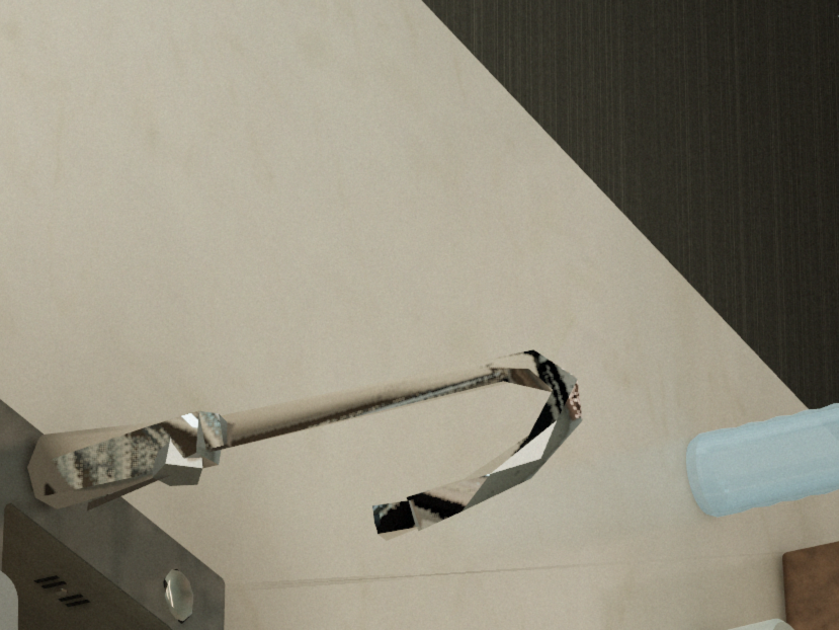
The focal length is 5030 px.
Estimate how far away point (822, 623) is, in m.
4.783
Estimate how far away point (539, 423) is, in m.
3.269
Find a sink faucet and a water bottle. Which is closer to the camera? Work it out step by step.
Sink faucet: pixel (172, 452), depth ≈ 347.8 cm
Water bottle: pixel (782, 450), depth ≈ 461.6 cm
Comparison: 347.8 < 461.6
Closer to the camera: sink faucet
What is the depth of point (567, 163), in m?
4.559
